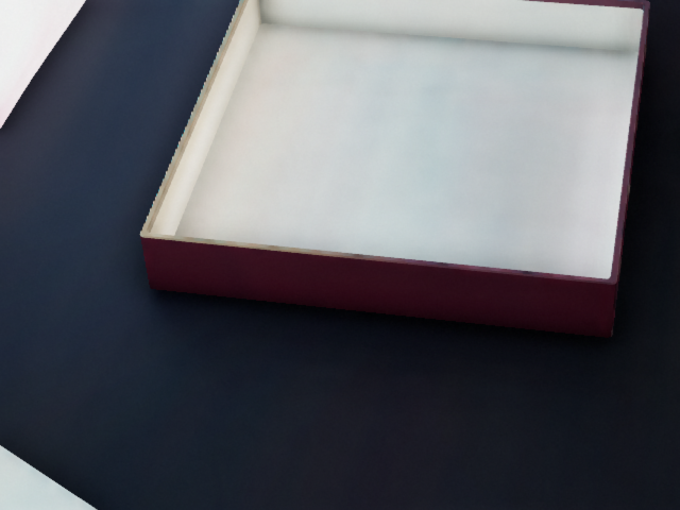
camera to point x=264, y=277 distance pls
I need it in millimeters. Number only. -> 430
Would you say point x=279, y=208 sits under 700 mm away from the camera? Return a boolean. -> True
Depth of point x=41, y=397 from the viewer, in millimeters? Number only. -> 417
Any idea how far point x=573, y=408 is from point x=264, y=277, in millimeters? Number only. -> 87
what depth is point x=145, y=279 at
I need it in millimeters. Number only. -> 447
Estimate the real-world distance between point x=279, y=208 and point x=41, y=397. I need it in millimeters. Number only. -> 88
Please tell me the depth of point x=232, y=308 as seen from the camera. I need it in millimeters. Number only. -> 437
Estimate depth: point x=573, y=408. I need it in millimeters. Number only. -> 405
